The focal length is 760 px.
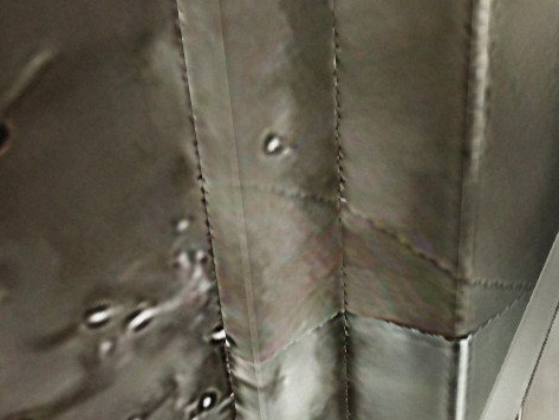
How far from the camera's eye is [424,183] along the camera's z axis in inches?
5.97

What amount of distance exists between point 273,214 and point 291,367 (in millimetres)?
42

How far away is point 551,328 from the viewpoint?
92 millimetres

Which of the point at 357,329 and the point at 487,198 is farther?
the point at 357,329

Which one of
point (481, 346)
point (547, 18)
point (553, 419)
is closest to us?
point (553, 419)

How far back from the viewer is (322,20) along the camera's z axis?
0.153 meters

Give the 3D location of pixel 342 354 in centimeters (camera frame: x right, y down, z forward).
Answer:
(1.6, 3.7, 19.3)

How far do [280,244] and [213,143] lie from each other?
0.027 meters

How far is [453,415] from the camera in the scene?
172 mm

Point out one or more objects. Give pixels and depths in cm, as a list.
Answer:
- square grey metal plate (558, 324): 10.0 cm

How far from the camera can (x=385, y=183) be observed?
160 millimetres

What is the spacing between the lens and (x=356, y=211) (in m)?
0.171

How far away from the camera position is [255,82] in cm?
14.6

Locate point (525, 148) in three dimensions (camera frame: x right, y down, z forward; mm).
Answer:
(50, -13, 152)

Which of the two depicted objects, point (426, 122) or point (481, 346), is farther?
point (481, 346)

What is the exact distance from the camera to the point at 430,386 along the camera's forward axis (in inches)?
6.82

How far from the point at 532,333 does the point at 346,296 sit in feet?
0.314

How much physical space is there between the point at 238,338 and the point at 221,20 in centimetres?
7.2
